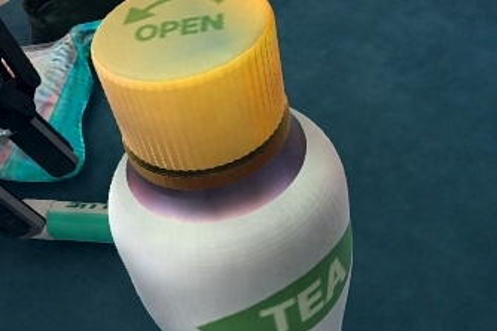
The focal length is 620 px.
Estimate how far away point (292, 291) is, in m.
0.15
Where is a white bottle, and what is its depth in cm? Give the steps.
Location: (261, 321)
Opposite edges: (128, 271), (352, 259)
Size in pixels = sqrt((352 - 128)^2 + (271 - 259)^2) = 224 px
True size: about 5.8 cm
Distance from the camera = focal length * true size / size in pixels = 620 * 5.8 / 224 = 16.1 cm
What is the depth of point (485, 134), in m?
0.39
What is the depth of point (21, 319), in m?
0.35
